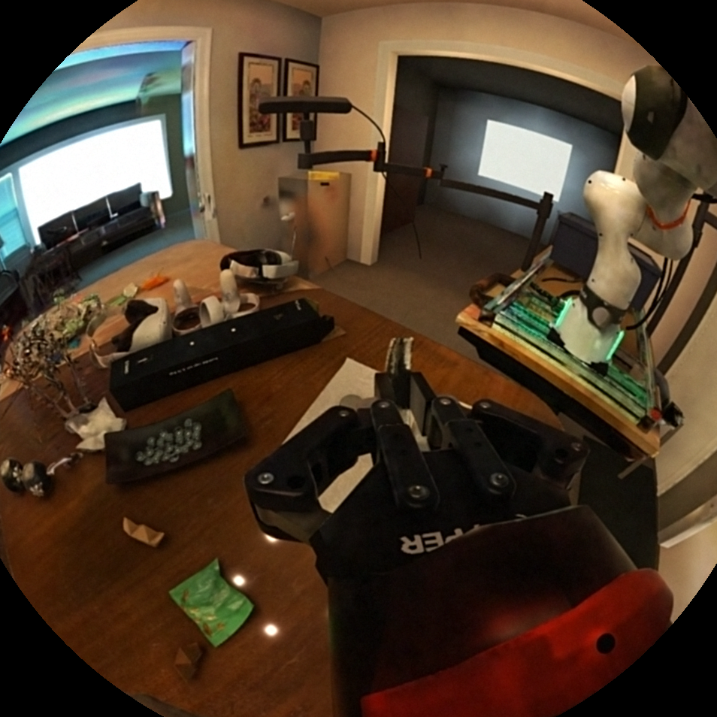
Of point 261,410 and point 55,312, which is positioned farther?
point 55,312

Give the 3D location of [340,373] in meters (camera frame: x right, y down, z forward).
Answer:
(-0.035, 0.029, 0.538)

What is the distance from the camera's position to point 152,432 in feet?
1.258

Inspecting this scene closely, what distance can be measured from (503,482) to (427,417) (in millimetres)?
66

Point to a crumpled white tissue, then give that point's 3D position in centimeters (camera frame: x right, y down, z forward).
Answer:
(95, 431), at (-46.8, 13.3, 34.7)

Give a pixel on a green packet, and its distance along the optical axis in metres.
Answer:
(201,605), 0.212 metres

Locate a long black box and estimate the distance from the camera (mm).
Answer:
(152,384), 423 mm

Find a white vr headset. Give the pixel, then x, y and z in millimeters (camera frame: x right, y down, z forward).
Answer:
[239, 261], at (-344, -278, 742)

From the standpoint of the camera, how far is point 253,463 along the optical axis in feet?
1.278

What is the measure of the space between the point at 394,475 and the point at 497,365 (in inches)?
25.34

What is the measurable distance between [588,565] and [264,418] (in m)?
0.472

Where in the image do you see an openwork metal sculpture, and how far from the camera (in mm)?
[46,368], 274 mm

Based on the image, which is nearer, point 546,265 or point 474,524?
point 474,524

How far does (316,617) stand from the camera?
9.39 inches

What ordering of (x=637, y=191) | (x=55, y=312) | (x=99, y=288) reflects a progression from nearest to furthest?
(x=637, y=191) → (x=55, y=312) → (x=99, y=288)

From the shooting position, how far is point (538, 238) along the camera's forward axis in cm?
80.6

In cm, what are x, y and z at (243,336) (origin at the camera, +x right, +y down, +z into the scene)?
(-21.1, -4.0, 49.7)

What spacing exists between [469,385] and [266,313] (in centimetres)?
43.3

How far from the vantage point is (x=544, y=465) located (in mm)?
87

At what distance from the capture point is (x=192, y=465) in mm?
369

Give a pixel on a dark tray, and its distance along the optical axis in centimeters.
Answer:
(121, 446), 34.2 centimeters

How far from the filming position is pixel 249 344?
0.499 m

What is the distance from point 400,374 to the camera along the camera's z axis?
16.3 cm
